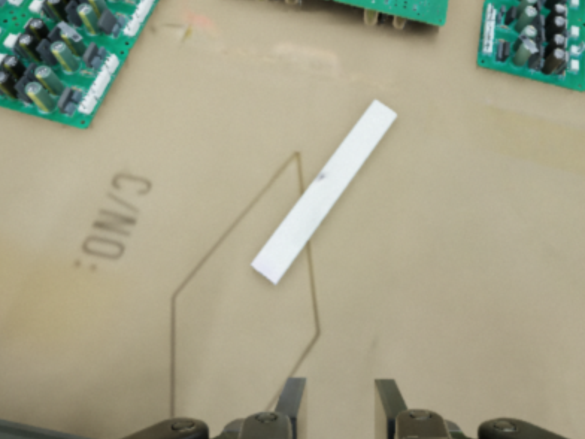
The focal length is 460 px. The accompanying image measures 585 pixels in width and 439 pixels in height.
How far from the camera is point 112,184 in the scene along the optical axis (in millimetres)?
309

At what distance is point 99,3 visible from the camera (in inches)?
13.23

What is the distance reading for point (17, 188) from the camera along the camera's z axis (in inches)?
12.08

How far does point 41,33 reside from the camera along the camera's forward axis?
0.328m

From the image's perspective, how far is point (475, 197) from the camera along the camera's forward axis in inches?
12.11

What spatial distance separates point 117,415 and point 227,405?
2.28 inches

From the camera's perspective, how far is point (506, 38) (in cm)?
35.3

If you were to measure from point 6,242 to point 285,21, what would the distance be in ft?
0.800

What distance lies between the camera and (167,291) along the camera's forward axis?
0.934 feet

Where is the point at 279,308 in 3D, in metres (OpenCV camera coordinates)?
(-0.007, 0.053, 0.281)

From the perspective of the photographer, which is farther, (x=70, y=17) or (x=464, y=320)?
(x=70, y=17)

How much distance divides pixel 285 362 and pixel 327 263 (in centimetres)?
6.3

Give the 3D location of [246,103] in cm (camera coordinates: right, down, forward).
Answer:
(-3.2, -8.3, 33.1)

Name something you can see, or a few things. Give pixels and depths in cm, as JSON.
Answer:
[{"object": "green circuit board", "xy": [532, 41], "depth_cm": 32.8}, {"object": "white flat stick", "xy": [335, 172], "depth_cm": 30.8}]

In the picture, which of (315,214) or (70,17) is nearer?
(315,214)

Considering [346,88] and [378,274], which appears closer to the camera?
[378,274]

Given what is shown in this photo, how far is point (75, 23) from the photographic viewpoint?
13.49 inches
